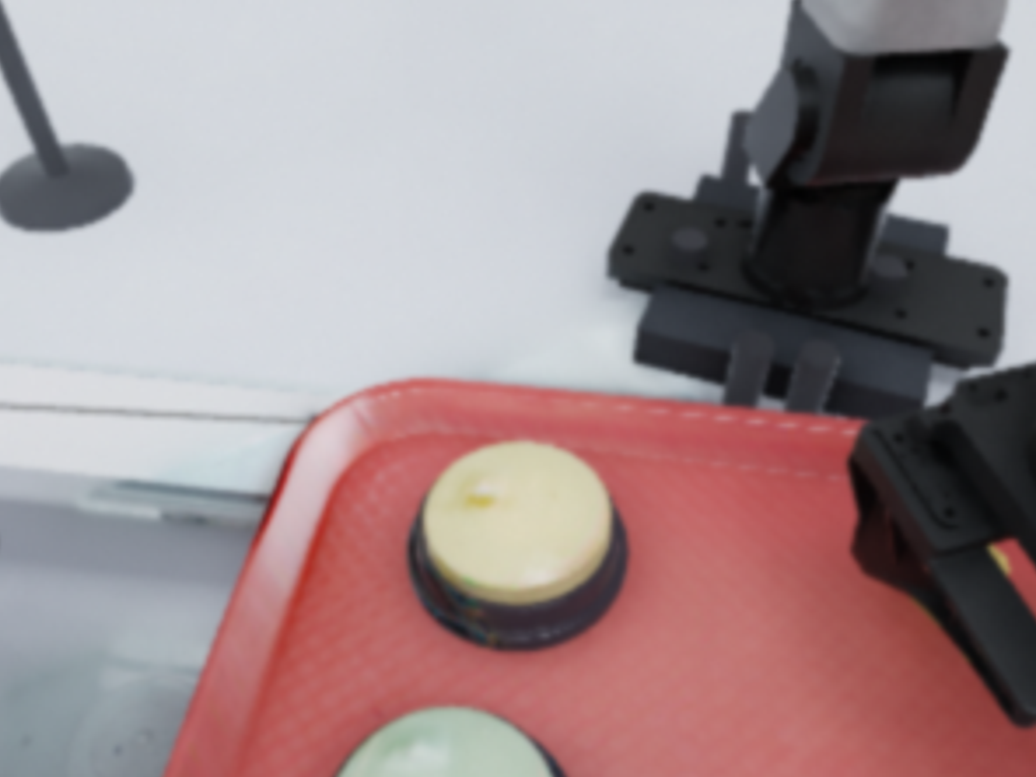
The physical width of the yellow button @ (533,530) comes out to 9.0 cm.
